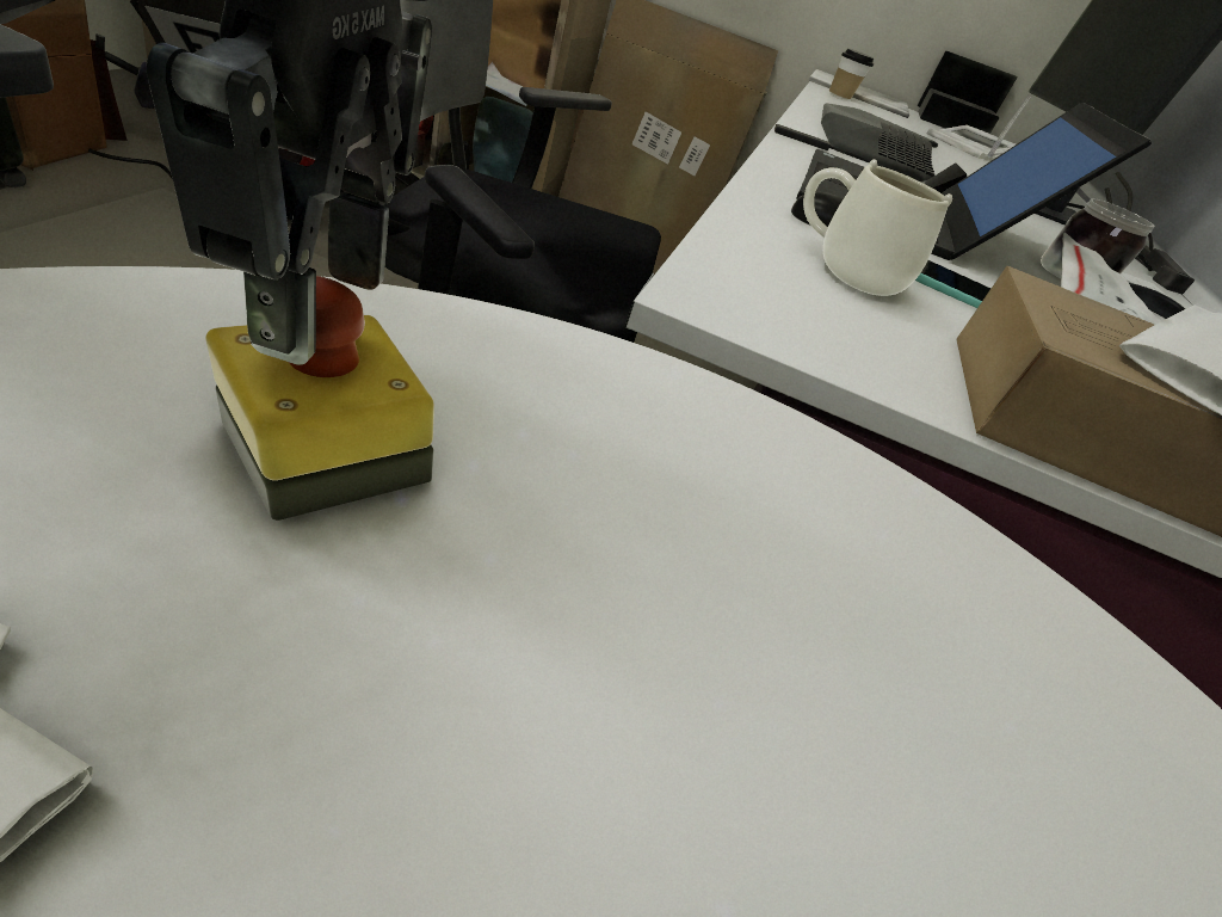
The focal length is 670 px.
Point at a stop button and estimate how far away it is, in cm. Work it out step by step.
Pixel: (364, 449)
Edges: (235, 448), (406, 361)
Size in pixels = sqrt((406 - 235)^2 + (448 - 361)^2) = 192 px
True size ≈ 8.2 cm
Depth = focal length * true size / size in pixels = 670 * 8.2 / 192 = 28.6 cm
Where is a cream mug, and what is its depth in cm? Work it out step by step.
Pixel: (875, 241)
Edges: (804, 196), (930, 254)
Size in pixels = sqrt((930 - 804)^2 + (254 - 196)^2) = 139 px
True size ≈ 14.8 cm
Depth = focal length * true size / size in pixels = 670 * 14.8 / 139 = 71.3 cm
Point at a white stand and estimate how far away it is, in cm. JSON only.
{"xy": [974, 143], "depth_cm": 166.2}
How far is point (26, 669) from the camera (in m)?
0.22
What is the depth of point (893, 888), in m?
0.24
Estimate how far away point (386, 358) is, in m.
0.30
